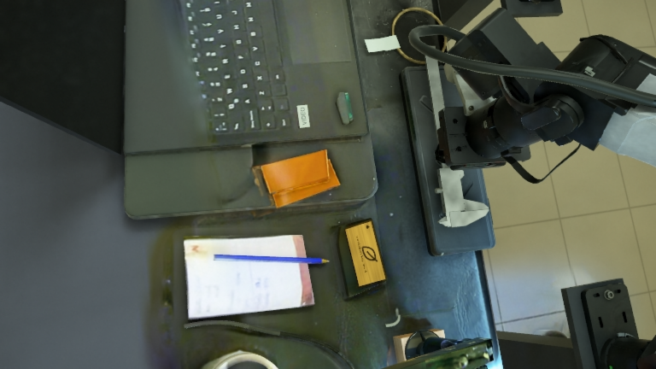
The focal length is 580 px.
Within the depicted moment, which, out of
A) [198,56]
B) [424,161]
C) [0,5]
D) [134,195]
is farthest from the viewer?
[424,161]

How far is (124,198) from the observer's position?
63.2 centimetres

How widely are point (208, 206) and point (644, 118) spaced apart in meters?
0.439

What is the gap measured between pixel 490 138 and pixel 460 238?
18.6 cm

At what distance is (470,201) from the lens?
72.5cm

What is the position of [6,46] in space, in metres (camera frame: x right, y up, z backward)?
(-0.237, 0.102, -0.427)

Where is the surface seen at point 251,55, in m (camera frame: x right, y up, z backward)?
(-0.091, 0.155, -0.692)

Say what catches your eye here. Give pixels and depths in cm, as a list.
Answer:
- silver vernier caliper (451, 203): 71.5 cm
- white masking tape roll (259, 359): 64.2 cm
- white paper notepad (276, 281): 67.9 cm
- rectangular wooden block (357, 240): 70.9 cm
- grey green usb stick (344, 96): 70.6 cm

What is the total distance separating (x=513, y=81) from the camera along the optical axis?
0.513m

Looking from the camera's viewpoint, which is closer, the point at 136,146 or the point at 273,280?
the point at 136,146

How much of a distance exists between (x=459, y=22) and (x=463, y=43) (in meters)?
0.575

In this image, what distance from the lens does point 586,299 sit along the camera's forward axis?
0.775m

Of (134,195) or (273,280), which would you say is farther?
(273,280)

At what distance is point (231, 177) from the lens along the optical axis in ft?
2.193

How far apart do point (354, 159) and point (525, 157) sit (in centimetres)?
20.1

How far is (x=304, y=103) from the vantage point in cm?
69.8

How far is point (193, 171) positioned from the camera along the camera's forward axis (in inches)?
25.88

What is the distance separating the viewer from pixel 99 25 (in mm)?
592
